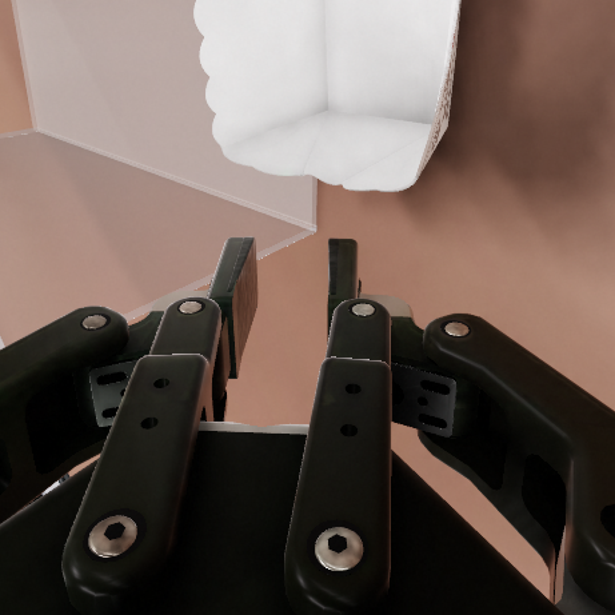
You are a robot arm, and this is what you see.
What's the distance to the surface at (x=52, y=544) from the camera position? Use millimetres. Somewhere near 80 mm.
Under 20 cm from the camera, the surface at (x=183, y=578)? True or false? True
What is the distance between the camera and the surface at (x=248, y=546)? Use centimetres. The depth is 8 cm.
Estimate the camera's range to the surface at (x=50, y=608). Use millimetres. Approximately 73 mm.
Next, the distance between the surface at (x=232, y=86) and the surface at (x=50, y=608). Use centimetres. About 14 cm apart.
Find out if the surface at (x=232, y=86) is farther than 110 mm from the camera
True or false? True
